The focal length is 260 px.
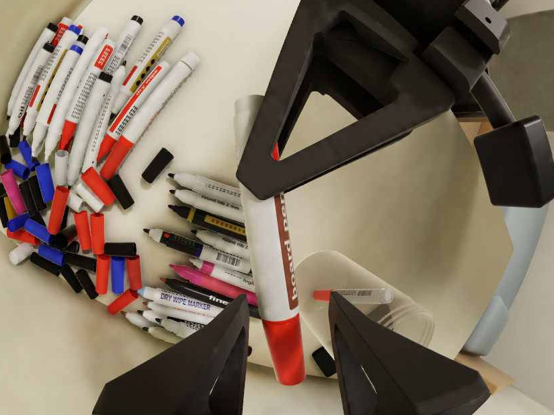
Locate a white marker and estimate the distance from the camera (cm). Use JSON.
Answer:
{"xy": [180, 70], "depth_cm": 22.5}

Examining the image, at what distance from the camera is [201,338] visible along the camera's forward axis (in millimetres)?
65

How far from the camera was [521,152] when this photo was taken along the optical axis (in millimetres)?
75

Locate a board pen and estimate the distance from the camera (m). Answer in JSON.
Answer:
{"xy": [266, 274], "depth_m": 0.097}

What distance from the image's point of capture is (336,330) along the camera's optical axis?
0.10 m

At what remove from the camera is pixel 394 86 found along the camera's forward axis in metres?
0.07

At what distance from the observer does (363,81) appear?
84 mm

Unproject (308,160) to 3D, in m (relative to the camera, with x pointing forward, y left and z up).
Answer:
(0.087, -0.011, 0.016)

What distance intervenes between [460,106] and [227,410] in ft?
1.87

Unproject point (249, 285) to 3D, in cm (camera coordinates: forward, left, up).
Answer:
(29.8, 3.4, -9.4)

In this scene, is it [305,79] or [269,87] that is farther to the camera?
[305,79]

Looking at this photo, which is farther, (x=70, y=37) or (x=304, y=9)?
(x=70, y=37)

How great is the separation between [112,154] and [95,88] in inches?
2.75

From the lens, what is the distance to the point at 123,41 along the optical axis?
0.20m

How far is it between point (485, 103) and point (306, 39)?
0.306ft

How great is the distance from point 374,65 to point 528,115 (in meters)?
0.32

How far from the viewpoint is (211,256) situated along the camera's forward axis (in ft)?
0.91

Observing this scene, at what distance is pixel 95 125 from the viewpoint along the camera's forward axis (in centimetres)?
21.0

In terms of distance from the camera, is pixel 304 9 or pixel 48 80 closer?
pixel 304 9
